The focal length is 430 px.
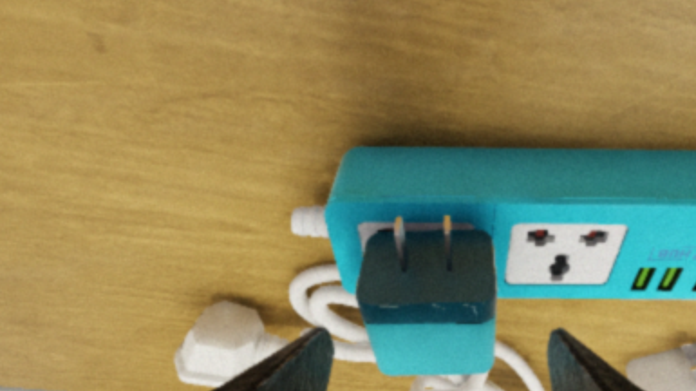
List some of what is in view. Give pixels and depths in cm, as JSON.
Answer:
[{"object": "blue power strip", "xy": [669, 247], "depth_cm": 11.8}, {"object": "small blue charger plug", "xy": [398, 297], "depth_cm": 11.5}]

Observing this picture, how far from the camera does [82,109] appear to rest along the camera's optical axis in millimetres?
170

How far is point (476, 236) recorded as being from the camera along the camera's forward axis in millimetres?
123

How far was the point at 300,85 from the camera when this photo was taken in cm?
14.4

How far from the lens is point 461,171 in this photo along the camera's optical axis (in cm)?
13.4

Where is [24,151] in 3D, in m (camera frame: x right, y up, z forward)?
(-0.106, 0.017, 0.190)

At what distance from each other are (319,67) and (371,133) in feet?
0.090

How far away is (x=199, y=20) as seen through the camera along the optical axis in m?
0.137

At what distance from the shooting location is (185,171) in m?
0.181

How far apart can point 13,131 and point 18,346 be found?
0.172 meters

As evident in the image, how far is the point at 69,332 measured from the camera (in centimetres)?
28.4

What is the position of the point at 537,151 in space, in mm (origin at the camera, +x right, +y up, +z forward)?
(67, 16, 135)

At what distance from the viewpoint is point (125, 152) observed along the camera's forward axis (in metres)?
0.181

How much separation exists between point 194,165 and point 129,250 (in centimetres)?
6.7
